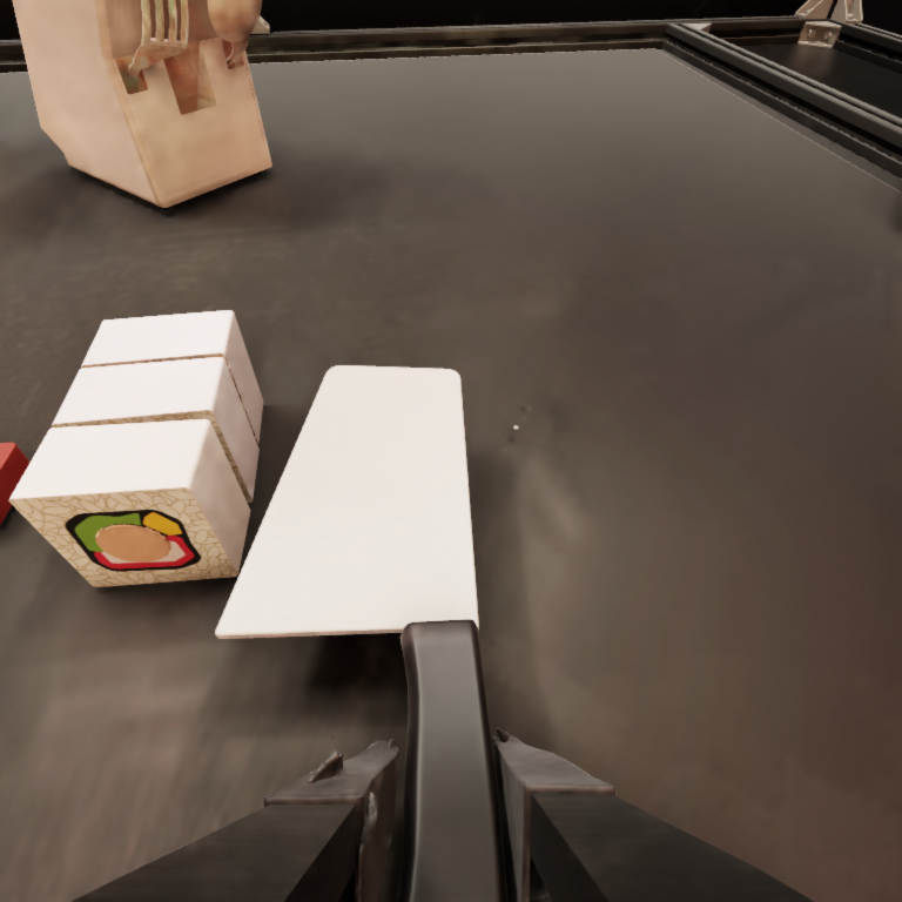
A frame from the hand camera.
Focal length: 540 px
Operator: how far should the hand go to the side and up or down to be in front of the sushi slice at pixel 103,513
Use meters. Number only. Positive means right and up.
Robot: (-0.073, +0.040)
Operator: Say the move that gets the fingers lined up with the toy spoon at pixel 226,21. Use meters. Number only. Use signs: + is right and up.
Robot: (-0.098, +0.231)
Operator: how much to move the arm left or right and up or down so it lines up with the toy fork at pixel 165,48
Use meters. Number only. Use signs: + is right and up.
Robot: (-0.119, +0.213)
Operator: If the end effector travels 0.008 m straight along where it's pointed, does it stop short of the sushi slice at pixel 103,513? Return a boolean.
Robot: True
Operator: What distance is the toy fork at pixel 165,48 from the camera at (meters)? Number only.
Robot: 0.230
